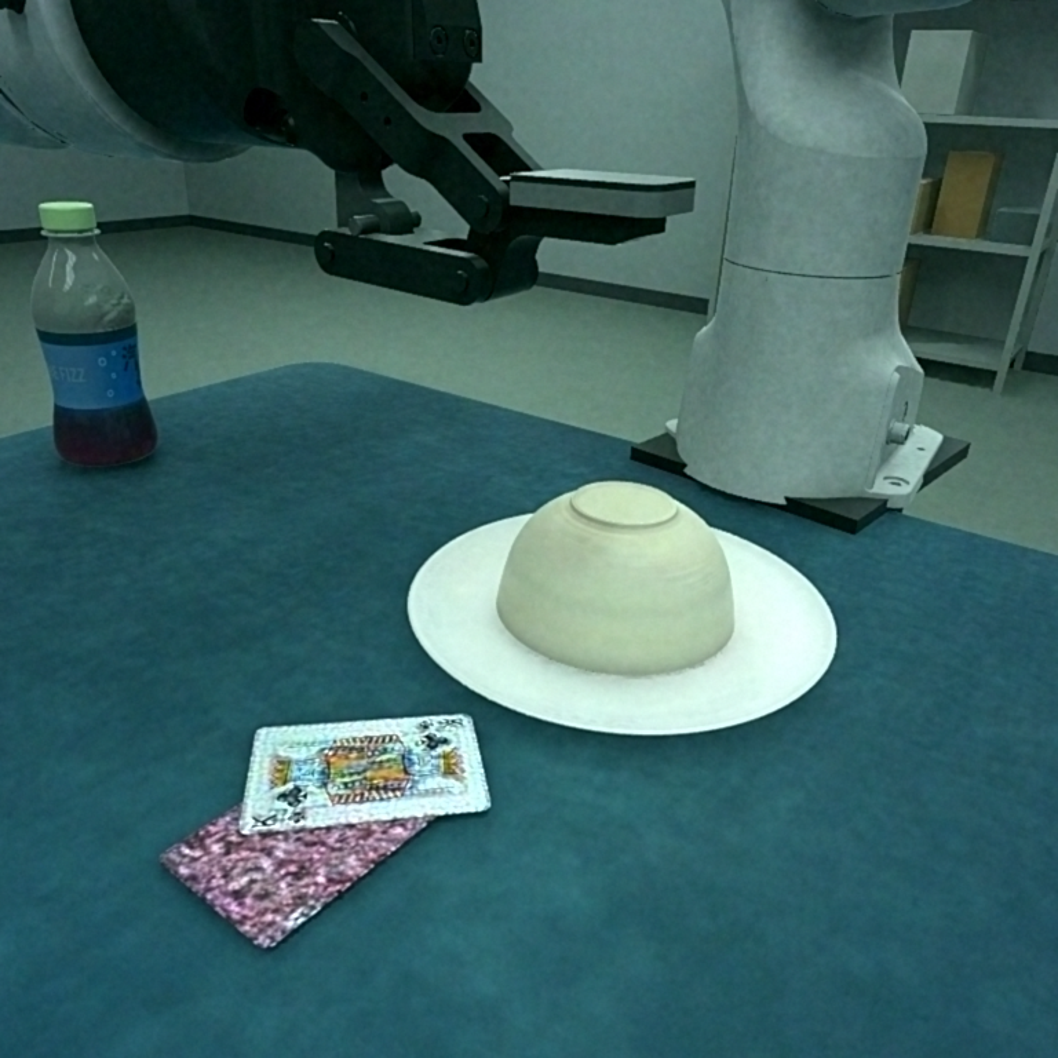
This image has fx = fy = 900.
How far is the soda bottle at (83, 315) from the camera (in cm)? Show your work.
Actual span ~ 14.6 cm
Opposite edges: (69, 231), (110, 465)
Span in the image = sqrt((110 - 69)**2 + (465 - 231)**2) = 238 px
Depth = focal length * actual span / span in the image = 900 * 14.6 / 238 = 55.2 cm
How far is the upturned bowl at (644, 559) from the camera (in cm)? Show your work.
Actual span ~ 10.6 cm
Opposite edges: (500, 578), (731, 578)
Span in the image = 731 - 500 = 231 px
Depth = focal length * actual span / span in the image = 900 * 10.6 / 231 = 41.3 cm
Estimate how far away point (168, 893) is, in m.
0.286
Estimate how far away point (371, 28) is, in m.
0.212
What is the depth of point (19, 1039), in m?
0.241
